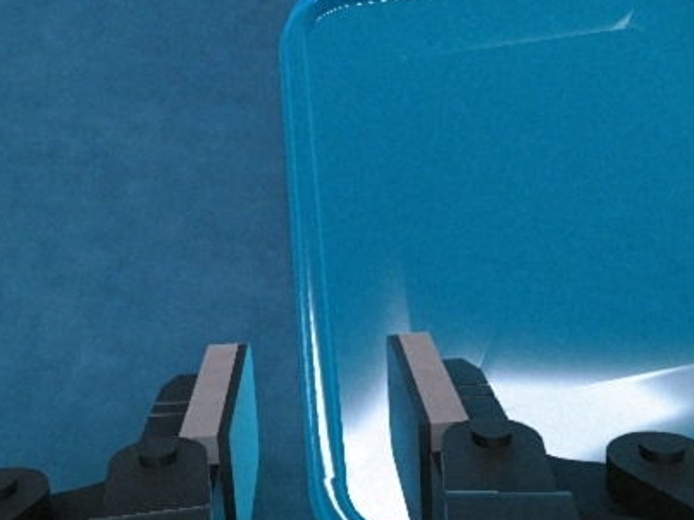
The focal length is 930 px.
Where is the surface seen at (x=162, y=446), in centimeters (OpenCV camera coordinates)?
(-2.2, 2.3, 11.1)

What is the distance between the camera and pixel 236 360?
0.14m

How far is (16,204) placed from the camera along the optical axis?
0.686 ft

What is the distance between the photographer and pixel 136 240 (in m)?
0.21

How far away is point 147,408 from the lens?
0.621 feet

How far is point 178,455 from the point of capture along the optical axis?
0.368 ft

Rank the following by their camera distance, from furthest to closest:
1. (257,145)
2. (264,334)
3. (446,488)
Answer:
(257,145)
(264,334)
(446,488)

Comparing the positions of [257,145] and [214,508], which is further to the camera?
[257,145]

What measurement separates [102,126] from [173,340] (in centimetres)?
5.8

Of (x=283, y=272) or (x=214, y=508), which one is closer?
(x=214, y=508)

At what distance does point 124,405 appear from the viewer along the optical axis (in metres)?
0.19

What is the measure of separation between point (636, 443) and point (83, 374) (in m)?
0.12

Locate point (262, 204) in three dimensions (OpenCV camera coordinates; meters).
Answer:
(-0.019, -0.013, 0.211)

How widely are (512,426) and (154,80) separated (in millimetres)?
143

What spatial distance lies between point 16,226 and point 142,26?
0.06 meters

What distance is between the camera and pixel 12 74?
22.4 cm

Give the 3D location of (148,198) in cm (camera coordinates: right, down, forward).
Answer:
(-4.5, -1.4, 21.1)

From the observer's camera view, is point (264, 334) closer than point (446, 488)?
No

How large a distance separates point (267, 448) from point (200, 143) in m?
0.07

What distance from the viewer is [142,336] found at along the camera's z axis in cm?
19.6

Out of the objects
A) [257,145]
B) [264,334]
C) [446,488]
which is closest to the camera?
[446,488]

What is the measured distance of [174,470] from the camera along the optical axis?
0.356ft

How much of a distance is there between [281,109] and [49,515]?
0.444 ft
